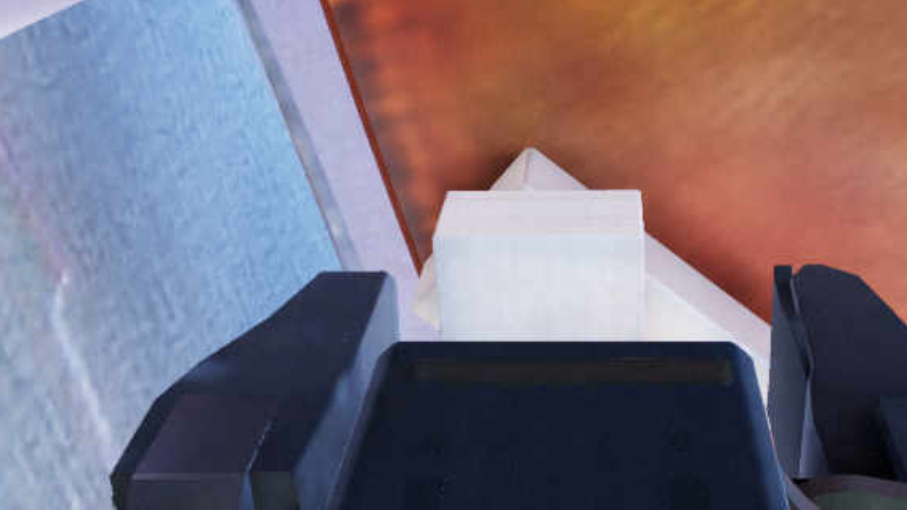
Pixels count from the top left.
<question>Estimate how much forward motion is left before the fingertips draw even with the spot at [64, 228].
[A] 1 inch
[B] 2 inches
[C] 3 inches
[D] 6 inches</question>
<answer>D</answer>
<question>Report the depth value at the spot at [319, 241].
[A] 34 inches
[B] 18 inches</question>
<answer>B</answer>
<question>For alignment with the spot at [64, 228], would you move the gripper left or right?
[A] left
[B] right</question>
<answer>A</answer>
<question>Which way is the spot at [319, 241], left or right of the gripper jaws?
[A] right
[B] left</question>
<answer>B</answer>
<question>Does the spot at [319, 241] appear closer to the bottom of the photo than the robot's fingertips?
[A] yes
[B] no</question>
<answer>B</answer>
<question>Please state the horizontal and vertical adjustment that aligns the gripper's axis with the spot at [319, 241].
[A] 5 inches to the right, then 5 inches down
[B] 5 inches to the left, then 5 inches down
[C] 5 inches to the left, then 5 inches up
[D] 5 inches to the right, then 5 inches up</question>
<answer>B</answer>
